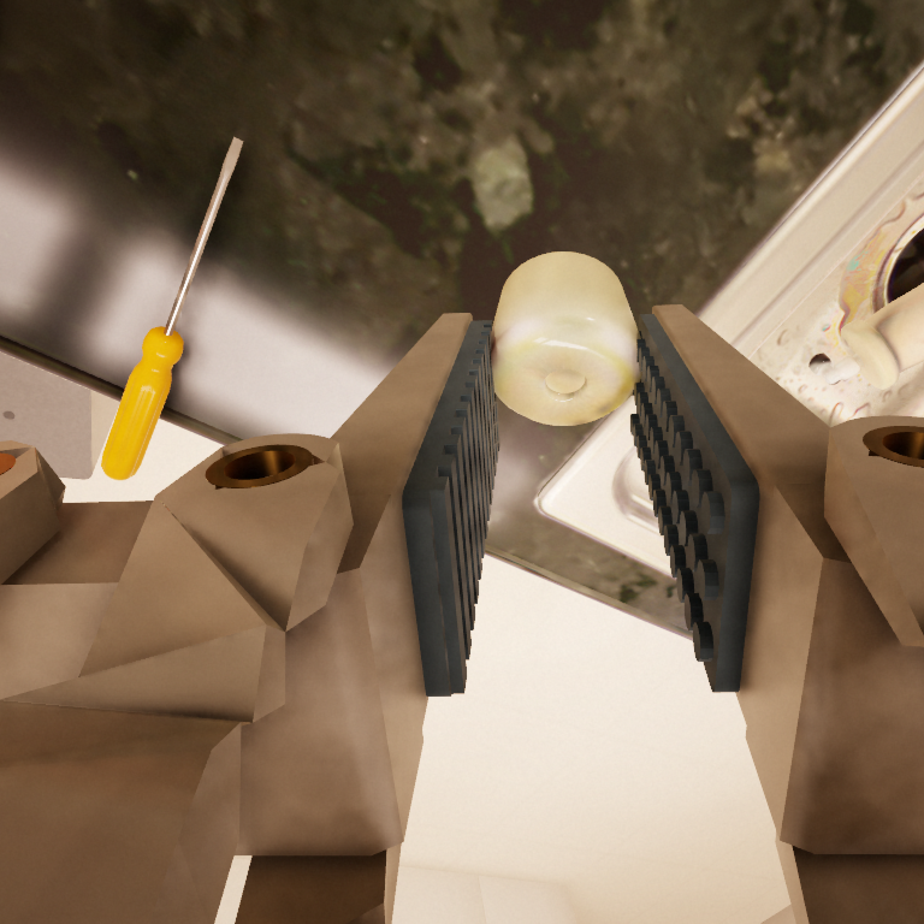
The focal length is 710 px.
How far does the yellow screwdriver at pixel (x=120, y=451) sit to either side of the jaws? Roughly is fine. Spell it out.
six inches to the left
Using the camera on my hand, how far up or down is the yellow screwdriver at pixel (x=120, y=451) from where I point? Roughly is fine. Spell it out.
three inches down
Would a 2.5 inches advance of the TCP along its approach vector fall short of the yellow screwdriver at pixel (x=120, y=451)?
yes
